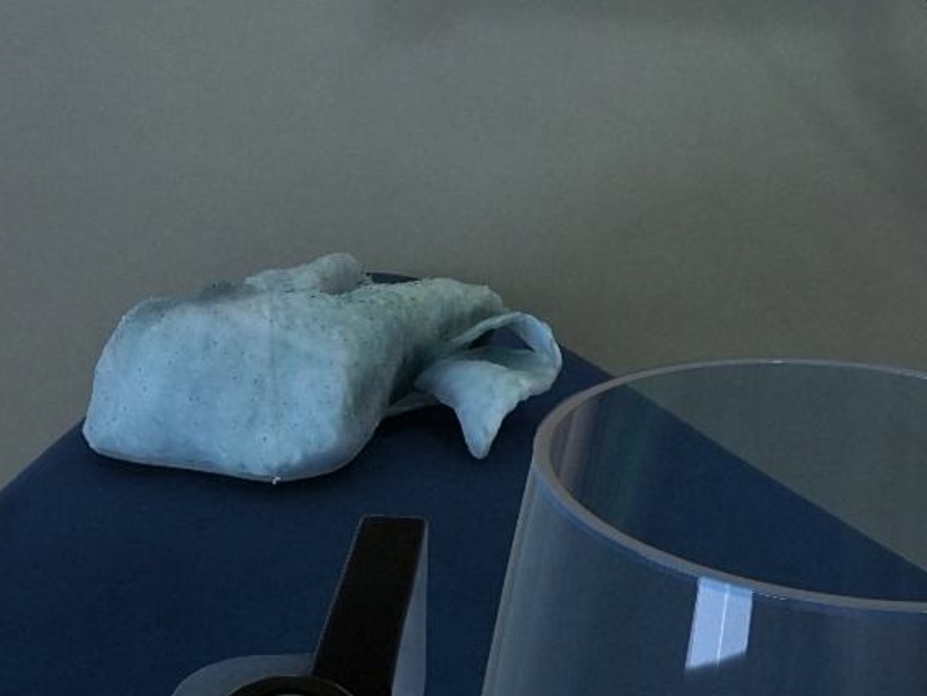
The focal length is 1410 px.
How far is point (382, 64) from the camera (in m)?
0.69
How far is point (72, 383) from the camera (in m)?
0.69
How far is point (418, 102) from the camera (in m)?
0.70
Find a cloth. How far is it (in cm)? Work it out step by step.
Location: (270, 337)
Edges: (91, 396), (553, 337)
Span in the image = sqrt((553 - 91)**2 + (396 - 337)**2) = 466 px
True span ~ 14.9 cm
Distance from the camera = focal length * true span / span in the image = 1410 * 14.9 / 466 = 45.1 cm
